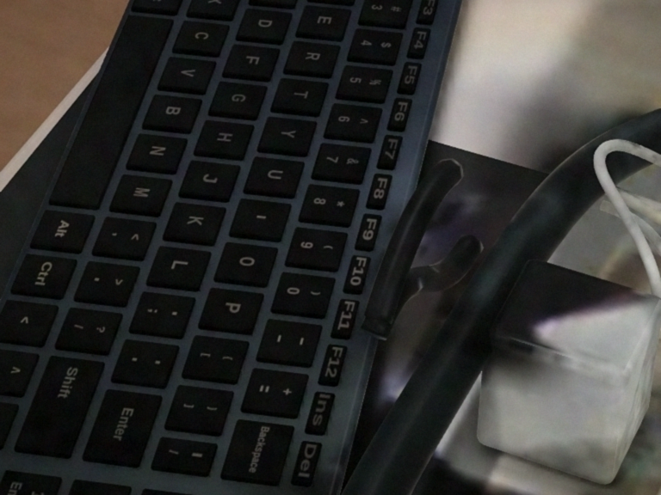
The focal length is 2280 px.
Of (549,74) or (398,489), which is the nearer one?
(398,489)

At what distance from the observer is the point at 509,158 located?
70.0 cm

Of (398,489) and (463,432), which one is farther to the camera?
(463,432)

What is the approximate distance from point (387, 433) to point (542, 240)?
3.47 inches

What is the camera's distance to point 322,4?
28.82 inches

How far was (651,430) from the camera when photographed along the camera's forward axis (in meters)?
0.62

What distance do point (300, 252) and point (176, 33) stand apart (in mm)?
114

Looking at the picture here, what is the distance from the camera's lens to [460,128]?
0.71 metres

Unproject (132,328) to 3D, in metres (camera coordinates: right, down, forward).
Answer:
(-0.054, 0.022, 0.621)

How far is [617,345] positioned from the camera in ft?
1.90

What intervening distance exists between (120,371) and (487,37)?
202mm

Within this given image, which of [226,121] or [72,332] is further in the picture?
[226,121]

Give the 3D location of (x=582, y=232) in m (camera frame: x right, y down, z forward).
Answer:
(0.075, -0.004, 0.676)

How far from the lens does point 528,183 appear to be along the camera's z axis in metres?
0.69

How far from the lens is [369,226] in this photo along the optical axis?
0.65 meters

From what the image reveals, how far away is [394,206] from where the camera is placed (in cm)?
65.8

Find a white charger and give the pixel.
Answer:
[552,406]
